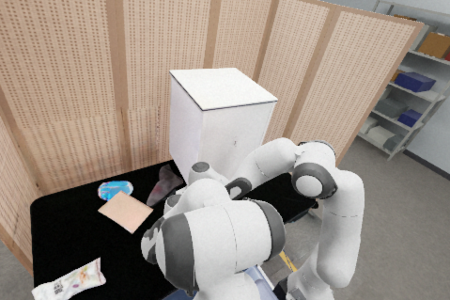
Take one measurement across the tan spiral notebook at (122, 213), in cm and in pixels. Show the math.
Physical span ~ 14.8 cm
Edge pixels: (116, 222), (133, 197)
Span in pixels = sqrt((133 - 116)**2 + (222 - 197)**2) = 30 px
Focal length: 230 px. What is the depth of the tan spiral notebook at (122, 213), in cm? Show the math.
Distance from the camera = focal length * physical span / span in pixels = 230 * 14.8 / 30 = 113.5 cm
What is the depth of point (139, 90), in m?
1.292
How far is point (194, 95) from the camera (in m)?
0.997
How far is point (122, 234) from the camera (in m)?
1.050
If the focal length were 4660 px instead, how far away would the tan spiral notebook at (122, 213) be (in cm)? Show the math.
Distance from the camera = focal length * physical span / span in pixels = 4660 * 14.8 / 30 = 2298.9 cm
